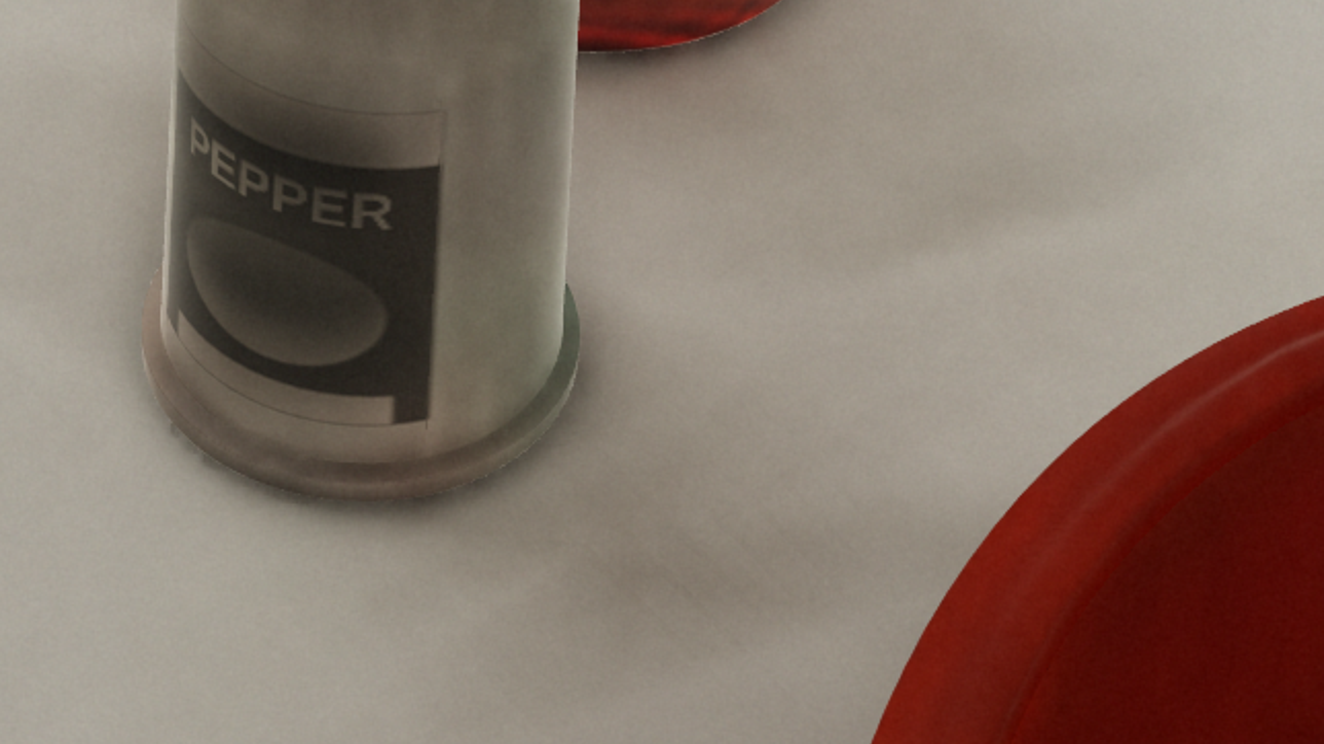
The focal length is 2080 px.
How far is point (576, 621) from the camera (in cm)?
20.4
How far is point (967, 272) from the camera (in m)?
0.25
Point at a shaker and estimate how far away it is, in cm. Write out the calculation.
Position in the image: (434, 50)
Edge pixels: (171, 99), (573, 99)
Apparent span = 573 - 171 = 402 px
True span ≈ 3.8 cm
Distance from the camera = focal length × true span / apparent span = 2080 × 3.8 / 402 = 19.7 cm
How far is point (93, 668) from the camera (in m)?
0.19
